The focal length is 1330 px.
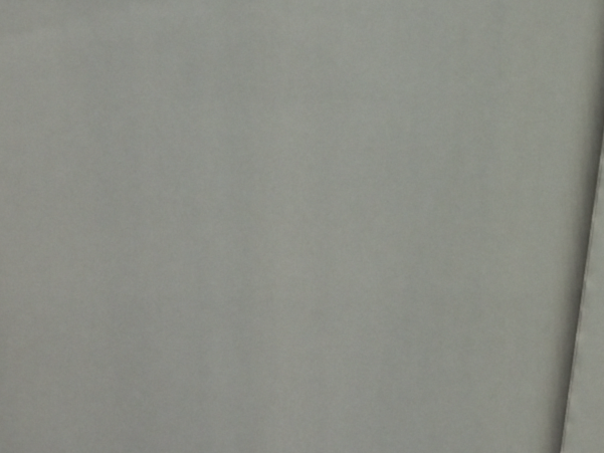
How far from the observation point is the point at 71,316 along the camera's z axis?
0.435 metres

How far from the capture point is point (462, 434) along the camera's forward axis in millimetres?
434

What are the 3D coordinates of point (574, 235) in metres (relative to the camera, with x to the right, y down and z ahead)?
(0.080, 0.003, 0.390)

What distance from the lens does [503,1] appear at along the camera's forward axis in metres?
0.358

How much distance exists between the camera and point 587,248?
39.2cm

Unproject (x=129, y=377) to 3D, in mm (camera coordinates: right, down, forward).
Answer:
(-58, 51, 444)

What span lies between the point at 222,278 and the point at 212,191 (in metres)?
0.031

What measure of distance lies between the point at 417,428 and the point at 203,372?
7.3 centimetres

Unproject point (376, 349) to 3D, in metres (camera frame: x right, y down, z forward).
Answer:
(0.024, 0.039, 0.422)

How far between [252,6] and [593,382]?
15.4 centimetres

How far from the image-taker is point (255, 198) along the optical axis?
402 mm

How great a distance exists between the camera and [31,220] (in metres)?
0.419

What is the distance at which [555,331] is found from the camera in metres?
0.408

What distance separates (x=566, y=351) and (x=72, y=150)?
0.164 metres

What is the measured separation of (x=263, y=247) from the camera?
0.410 metres

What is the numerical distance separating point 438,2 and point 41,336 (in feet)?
0.580

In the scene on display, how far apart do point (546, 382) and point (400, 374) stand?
0.046 metres

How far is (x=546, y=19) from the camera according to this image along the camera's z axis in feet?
1.177
